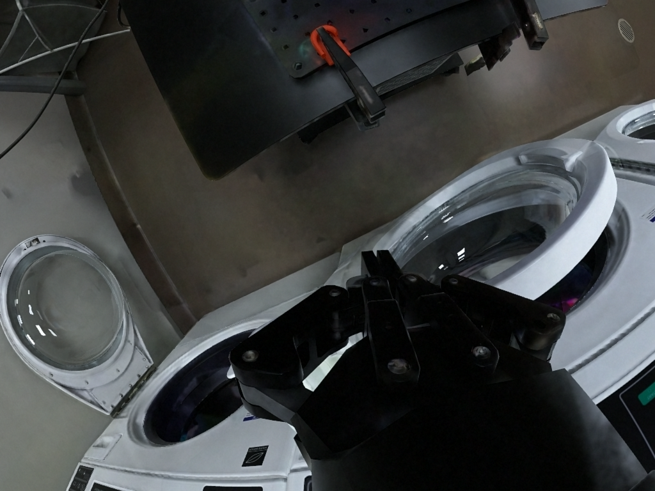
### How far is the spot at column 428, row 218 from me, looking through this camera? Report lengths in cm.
~66 cm

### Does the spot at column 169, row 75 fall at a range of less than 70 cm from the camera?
Yes

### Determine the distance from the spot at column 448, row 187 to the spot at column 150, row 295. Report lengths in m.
~1.20 m

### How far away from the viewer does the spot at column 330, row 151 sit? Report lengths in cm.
~102 cm

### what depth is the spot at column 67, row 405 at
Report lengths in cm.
~57 cm

